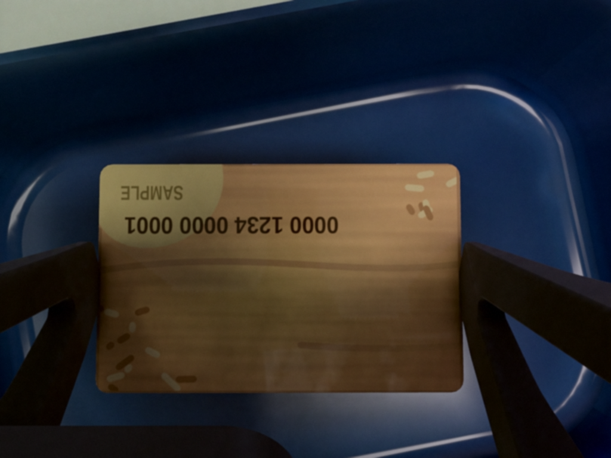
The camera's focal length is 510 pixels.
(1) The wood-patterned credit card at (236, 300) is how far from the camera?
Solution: Close to 4.8 inches.
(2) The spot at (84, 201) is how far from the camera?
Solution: Close to 8.0 inches.
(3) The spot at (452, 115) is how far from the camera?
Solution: Close to 8.0 inches.
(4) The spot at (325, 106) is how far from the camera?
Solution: Close to 8.0 inches.
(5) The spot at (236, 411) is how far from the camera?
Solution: Close to 7.9 inches.
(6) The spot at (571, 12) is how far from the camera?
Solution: Close to 6.2 inches.
